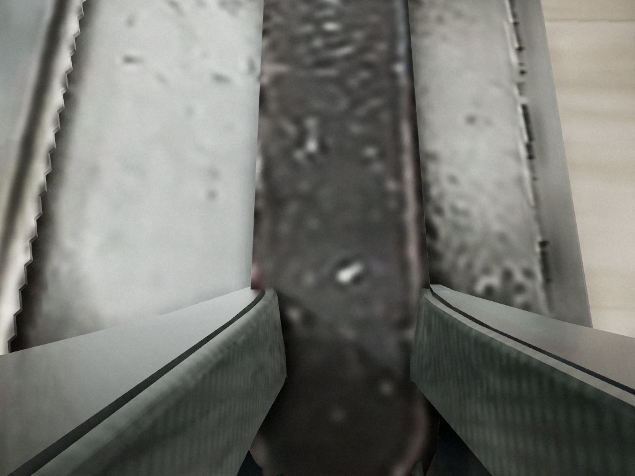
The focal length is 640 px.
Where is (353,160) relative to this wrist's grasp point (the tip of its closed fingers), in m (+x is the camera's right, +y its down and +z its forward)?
(0.001, -0.021, 0.002)

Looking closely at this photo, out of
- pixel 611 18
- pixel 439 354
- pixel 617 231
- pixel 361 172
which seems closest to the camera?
pixel 439 354

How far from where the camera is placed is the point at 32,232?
8.2 centimetres

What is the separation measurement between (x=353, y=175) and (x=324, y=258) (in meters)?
0.011

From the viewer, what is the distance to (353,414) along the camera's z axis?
65 mm

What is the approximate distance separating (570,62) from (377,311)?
15.52 inches

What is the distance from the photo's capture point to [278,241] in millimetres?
73

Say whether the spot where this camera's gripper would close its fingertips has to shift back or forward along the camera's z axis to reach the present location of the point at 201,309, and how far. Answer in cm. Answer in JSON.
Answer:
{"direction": "back", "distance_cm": 2.3}

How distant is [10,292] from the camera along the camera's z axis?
7.9 centimetres

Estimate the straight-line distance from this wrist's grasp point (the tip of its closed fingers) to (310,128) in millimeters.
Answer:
26

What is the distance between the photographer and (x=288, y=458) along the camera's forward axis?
6.3cm

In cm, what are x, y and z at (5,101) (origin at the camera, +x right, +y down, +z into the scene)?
(-4.3, -1.9, 8.9)

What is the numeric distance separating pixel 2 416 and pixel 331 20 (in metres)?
0.074

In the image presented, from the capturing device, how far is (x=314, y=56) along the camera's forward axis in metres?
0.083

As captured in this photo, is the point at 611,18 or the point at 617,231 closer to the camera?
the point at 617,231

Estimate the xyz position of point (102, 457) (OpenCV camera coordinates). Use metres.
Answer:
(-0.006, 0.006, 0.018)

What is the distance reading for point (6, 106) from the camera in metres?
0.088

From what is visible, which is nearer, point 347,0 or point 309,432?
point 309,432

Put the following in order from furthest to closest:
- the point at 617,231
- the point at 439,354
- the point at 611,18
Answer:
the point at 611,18
the point at 617,231
the point at 439,354

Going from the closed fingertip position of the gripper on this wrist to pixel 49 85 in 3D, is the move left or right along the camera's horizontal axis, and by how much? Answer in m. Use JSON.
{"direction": "left", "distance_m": 0.040}

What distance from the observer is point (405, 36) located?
85 mm

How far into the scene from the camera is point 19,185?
0.084m

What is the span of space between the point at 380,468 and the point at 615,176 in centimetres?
36.6

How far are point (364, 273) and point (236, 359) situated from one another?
0.112ft

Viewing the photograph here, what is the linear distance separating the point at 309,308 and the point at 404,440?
1.7 cm

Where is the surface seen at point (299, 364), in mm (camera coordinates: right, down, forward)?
(-2, 13, 67)

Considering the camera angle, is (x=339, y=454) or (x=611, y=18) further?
(x=611, y=18)
